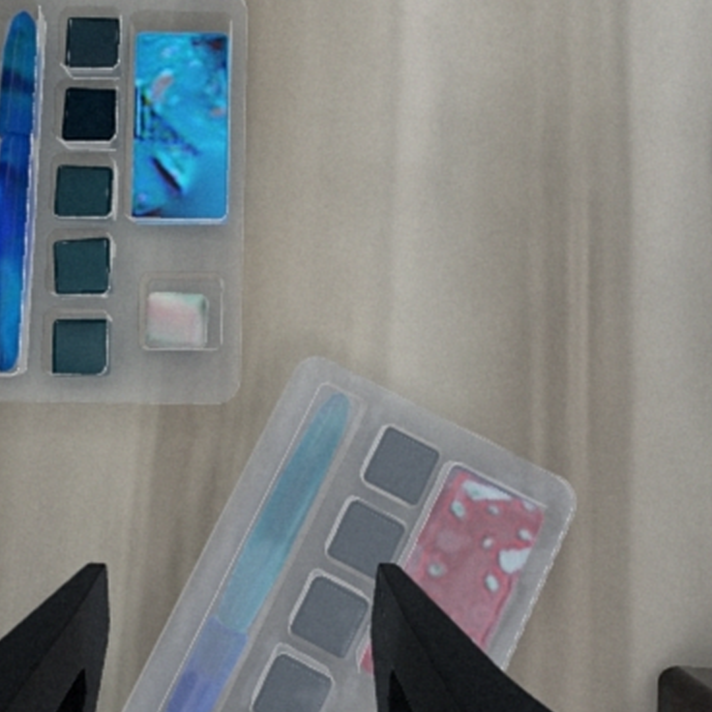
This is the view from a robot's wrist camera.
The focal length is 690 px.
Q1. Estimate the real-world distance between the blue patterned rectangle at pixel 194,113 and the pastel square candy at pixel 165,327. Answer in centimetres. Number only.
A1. 7.9

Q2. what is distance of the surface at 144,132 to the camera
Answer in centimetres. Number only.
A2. 23.5

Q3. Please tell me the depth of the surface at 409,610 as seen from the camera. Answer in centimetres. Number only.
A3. 9.1

